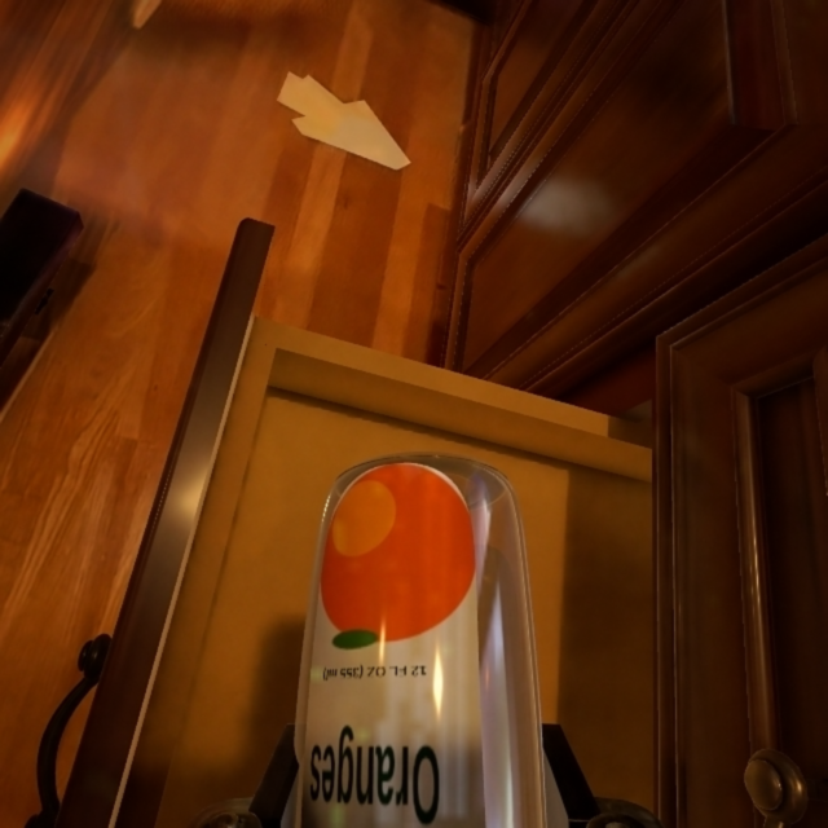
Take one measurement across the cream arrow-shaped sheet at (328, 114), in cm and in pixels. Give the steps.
Real span ≈ 21.3 cm
Opposite edges: (279, 93), (398, 145)
Span in the image = √((398 - 279)² + (145 - 93)²) = 130 px
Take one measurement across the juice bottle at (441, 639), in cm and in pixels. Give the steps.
Real span ≈ 5.5 cm
Opposite edges: (304, 639), (533, 639)
Span in the image = 533 - 304 = 229 px
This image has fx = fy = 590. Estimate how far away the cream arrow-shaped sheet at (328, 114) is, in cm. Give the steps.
Depth = focal length · real span / span in the image = 590 · 21.3 / 130 = 96.7 cm
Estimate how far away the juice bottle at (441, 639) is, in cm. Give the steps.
Depth = focal length · real span / span in the image = 590 · 5.5 / 229 = 14.2 cm
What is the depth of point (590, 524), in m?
0.440
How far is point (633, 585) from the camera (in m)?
0.436
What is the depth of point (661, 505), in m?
0.314
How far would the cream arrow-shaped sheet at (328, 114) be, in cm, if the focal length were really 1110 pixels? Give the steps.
Depth = focal length · real span / span in the image = 1110 · 21.3 / 130 = 181.9 cm
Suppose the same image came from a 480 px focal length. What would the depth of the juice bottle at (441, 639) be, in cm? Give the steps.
Depth = focal length · real span / span in the image = 480 · 5.5 / 229 = 11.5 cm
